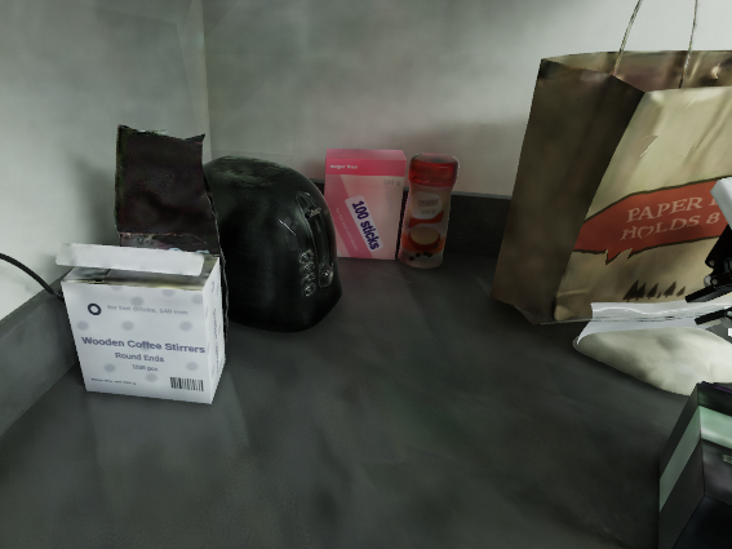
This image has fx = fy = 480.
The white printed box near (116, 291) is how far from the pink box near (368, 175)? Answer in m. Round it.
0.43
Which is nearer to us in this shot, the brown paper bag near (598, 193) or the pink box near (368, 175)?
brown paper bag
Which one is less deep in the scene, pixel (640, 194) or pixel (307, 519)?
pixel (307, 519)
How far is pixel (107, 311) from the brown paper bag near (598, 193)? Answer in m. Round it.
0.50
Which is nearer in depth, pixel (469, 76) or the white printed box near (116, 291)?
white printed box near (116, 291)
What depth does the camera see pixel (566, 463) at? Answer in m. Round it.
0.50
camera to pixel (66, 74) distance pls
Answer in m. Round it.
0.45
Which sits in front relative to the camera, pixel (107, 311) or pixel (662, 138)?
pixel (107, 311)
